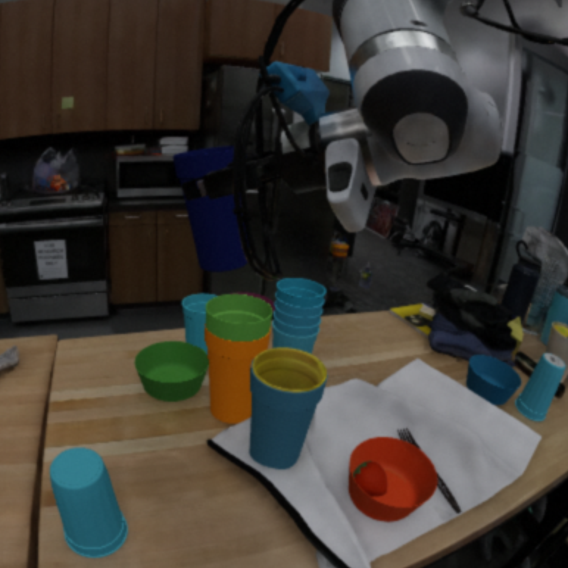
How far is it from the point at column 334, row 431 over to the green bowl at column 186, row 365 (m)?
0.277 m
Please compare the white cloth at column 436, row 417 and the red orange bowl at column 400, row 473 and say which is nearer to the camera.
the red orange bowl
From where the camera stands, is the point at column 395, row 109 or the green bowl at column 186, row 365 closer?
the point at column 395, row 109
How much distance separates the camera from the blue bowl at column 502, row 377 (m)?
0.740 m
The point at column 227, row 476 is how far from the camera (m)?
0.462 m
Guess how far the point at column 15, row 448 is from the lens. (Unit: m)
0.424 m
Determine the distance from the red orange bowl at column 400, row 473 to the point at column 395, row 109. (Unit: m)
0.448 m
